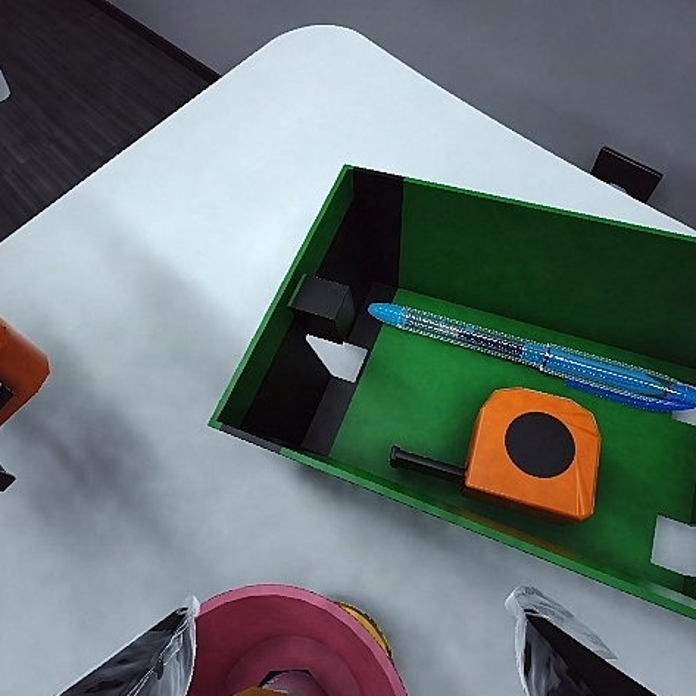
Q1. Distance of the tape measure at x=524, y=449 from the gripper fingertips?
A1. 11.7 centimetres

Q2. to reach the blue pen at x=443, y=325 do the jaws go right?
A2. yes

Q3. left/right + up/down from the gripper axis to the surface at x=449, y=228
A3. right 4.3 centimetres; up 9.0 centimetres

